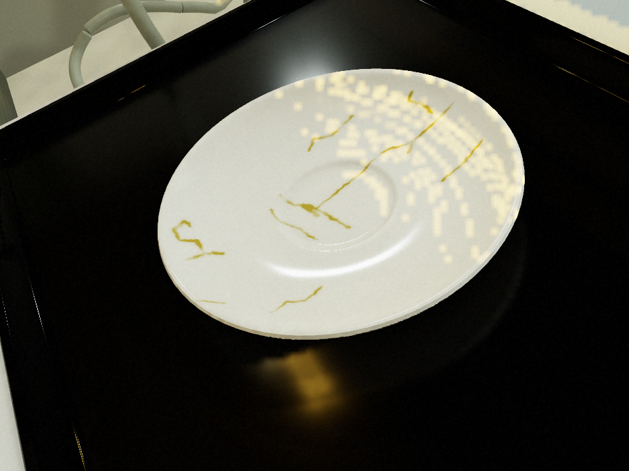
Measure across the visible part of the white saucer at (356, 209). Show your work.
Physical size: about 15.3 cm
Edges: (161, 255), (520, 152)
Size in pixels = sqrt((520 - 161)^2 + (255 - 152)^2) = 373 px
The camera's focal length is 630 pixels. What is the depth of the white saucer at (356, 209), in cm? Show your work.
Depth = focal length * physical size / size in pixels = 630 * 15.3 / 373 = 25.8 cm
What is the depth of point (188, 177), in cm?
29.7
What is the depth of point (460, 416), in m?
0.205
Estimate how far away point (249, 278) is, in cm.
25.4
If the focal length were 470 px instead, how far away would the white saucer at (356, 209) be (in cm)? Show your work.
Depth = focal length * physical size / size in pixels = 470 * 15.3 / 373 = 19.3 cm
